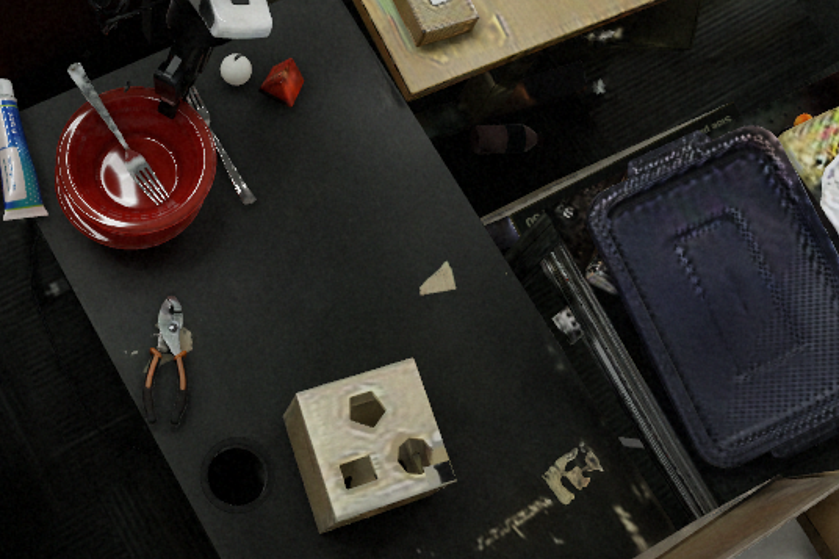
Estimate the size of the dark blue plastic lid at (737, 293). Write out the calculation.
Physical size ~ 39.7 cm
Edge pixels: (663, 145), (813, 446)
Size in the image = sqrt((813 - 663)**2 + (446 - 145)**2) = 336 px
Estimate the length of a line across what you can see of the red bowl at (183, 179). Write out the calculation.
Physical size ~ 17.6 cm
Edge pixels: (56, 159), (215, 159)
Size in the image = 215 - 56 = 159 px
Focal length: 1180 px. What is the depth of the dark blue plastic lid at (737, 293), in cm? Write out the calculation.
Depth = focal length * physical size / size in the image = 1180 * 39.7 / 336 = 139.4 cm
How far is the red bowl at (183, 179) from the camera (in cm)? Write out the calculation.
Depth = focal length * physical size / size in the image = 1180 * 17.6 / 159 = 130.6 cm
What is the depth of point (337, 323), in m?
1.45
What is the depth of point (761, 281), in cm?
142.4
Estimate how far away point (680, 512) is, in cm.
222.8
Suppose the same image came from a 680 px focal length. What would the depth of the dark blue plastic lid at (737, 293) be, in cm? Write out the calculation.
Depth = focal length * physical size / size in the image = 680 * 39.7 / 336 = 80.3 cm
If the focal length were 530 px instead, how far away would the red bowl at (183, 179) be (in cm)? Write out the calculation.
Depth = focal length * physical size / size in the image = 530 * 17.6 / 159 = 58.7 cm
